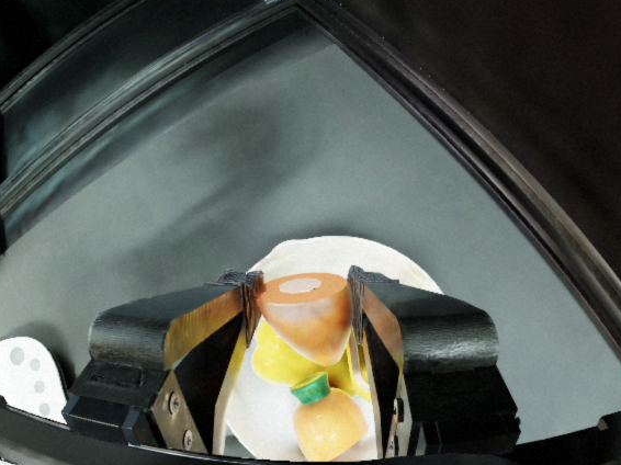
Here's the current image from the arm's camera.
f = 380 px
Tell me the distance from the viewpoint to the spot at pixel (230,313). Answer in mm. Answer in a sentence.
The camera is separated from the spot at pixel (230,313) by 112 mm.
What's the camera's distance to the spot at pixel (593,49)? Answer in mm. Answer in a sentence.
From the viewpoint of this photo, the spot at pixel (593,49) is 110 mm away.
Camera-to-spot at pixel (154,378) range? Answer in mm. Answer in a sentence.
The distance between the lens and the spot at pixel (154,378) is 68 mm.
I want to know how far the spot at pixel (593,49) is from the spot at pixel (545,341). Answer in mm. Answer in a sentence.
Measured point to point, the spot at pixel (593,49) and the spot at pixel (545,341) are 149 mm apart.
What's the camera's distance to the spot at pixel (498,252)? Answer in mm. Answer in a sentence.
The spot at pixel (498,252) lies at roughly 198 mm from the camera.
